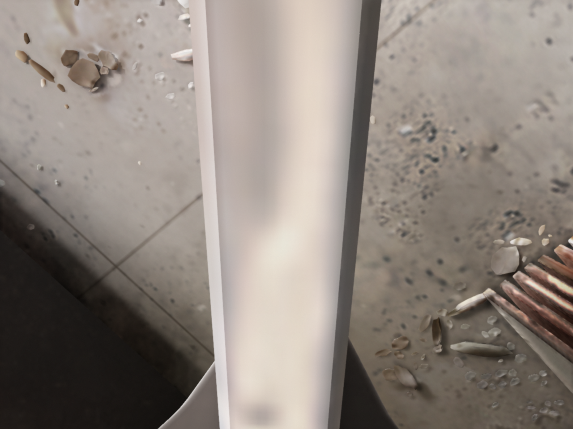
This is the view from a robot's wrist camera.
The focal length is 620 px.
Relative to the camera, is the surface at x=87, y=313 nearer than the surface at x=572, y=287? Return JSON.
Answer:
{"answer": false}
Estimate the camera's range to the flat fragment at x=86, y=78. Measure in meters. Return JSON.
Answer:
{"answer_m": 0.419}
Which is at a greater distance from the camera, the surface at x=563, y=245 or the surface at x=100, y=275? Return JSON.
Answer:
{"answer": "surface at x=100, y=275"}
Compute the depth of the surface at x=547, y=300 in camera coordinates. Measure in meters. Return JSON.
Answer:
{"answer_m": 0.395}
